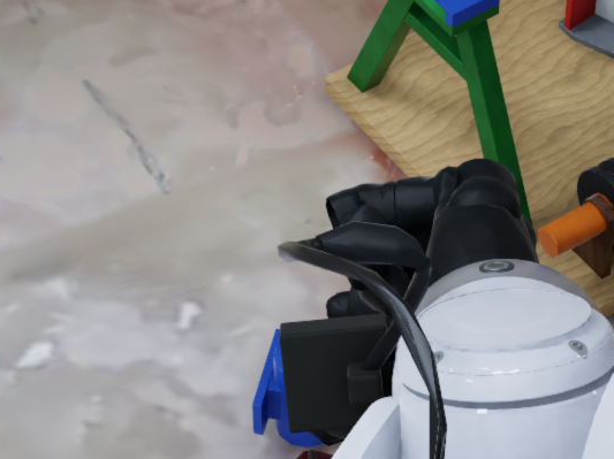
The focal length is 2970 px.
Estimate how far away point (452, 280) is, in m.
1.067
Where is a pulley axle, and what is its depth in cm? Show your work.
Pixel: (586, 214)
Endpoints: (541, 246), (601, 214)
Span in pixels = √((601 - 541)² + (246 - 214)²) = 68 px
Real span ≈ 2.9 cm
Depth = focal length · real span / span in pixels = 2970 · 2.9 / 68 = 126.7 cm
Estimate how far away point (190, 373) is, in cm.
128.6
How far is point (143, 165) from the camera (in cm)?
136.9
